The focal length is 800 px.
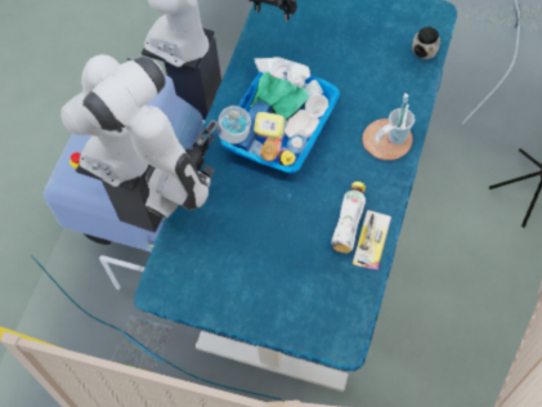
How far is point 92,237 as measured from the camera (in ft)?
10.912

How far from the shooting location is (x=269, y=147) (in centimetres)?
245.2

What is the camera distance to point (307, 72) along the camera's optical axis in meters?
2.586

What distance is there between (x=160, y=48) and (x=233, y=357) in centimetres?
119.9

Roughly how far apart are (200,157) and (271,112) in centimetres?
35.9

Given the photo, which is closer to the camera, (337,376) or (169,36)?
(169,36)

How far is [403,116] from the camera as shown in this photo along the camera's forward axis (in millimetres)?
2495

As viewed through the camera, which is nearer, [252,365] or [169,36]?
[169,36]

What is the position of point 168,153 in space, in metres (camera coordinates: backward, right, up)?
(-2.069, -0.267, 0.128)

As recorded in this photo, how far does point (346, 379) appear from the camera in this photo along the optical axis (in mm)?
3027

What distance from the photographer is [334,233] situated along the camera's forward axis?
2.397 meters

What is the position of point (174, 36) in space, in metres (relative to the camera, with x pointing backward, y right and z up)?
(-2.678, -0.322, 0.556)

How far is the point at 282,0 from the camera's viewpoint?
2.391m

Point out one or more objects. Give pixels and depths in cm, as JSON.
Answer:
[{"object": "green cloth", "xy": [276, 89], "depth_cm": 259.8}, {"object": "white bottle", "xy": [355, 201], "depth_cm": 241.9}, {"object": "yellow box", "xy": [267, 128], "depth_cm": 253.1}, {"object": "blue basket", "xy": [334, 93], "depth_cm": 259.1}, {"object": "light blue mug", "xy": [394, 138], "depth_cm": 254.2}]

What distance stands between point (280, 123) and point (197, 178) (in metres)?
0.427

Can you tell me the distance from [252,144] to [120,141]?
17.15 inches

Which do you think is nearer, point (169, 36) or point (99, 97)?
point (99, 97)

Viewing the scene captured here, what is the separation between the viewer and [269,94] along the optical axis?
8.528ft
